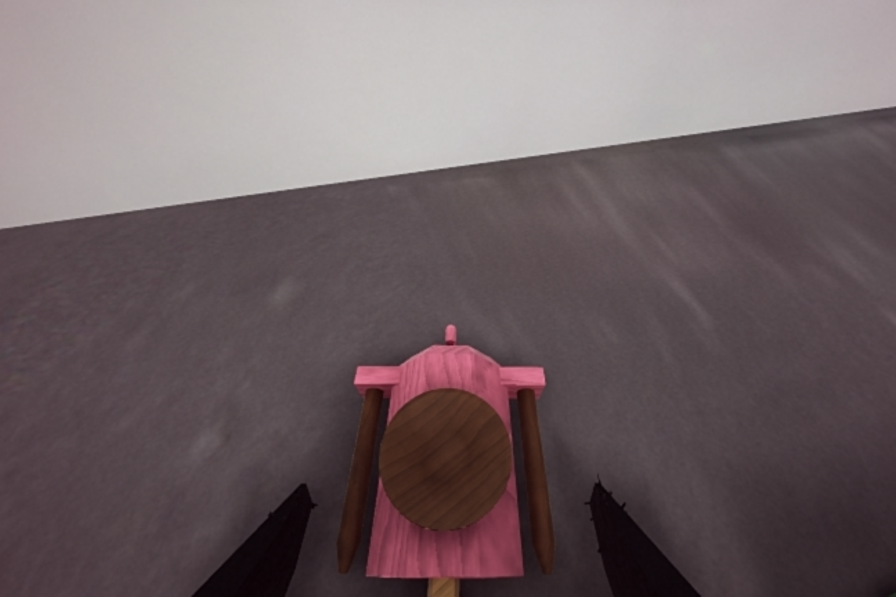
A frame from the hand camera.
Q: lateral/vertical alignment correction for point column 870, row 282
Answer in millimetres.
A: I'd say 263 millimeters to the right and 16 millimeters up.
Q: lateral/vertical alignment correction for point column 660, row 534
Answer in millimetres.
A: I'd say 81 millimeters to the right and 38 millimeters down.
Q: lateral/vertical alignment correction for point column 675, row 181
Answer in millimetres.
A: I'd say 184 millimeters to the right and 64 millimeters up.
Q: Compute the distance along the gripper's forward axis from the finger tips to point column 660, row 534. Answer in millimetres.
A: Roughly 10 millimeters ahead of the tips.
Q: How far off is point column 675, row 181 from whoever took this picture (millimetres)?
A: It's about 282 millimeters away.
